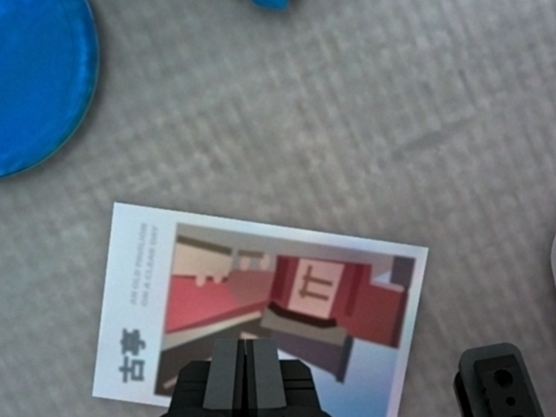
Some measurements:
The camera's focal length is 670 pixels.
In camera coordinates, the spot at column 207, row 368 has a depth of 6 inches.
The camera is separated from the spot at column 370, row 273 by 12 inches.
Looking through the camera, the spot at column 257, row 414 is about 5 inches away.
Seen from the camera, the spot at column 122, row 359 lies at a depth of 12 inches.
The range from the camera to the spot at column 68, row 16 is 11 inches.
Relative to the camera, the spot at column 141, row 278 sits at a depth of 12 inches.
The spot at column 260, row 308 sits 12 inches from the camera.
